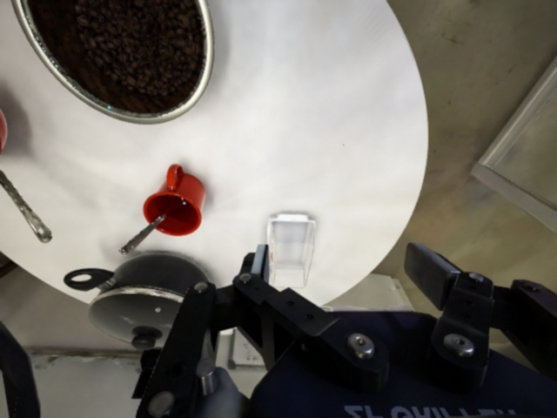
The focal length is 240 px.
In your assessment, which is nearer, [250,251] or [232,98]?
[232,98]

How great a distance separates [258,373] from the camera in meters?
1.258

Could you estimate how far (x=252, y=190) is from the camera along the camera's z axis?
47.9cm

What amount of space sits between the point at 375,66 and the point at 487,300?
378 millimetres

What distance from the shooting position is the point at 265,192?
1.585ft

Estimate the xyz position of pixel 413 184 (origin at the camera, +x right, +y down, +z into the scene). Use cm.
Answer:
(27.2, -5.0, 49.1)

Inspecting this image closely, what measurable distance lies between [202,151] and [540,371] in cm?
43.9

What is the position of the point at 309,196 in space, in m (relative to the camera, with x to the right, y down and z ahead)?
(0.063, -0.026, 0.495)

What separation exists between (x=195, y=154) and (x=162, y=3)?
20.5 centimetres

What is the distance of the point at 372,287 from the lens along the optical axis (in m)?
1.677

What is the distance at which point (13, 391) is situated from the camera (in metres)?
0.059

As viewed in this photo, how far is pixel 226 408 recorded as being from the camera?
6.3 cm

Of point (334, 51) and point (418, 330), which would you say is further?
point (334, 51)

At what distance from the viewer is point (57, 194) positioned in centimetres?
46.3

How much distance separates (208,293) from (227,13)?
0.366 metres

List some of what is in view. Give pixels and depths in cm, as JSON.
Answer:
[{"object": "silver bowl", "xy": [61, 59], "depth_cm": 28.5}, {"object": "clear box", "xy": [289, 263], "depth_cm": 49.2}, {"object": "red cup", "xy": [172, 185], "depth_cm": 39.1}]

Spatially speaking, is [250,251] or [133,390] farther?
[133,390]

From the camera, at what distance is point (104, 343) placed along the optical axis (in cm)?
121.9
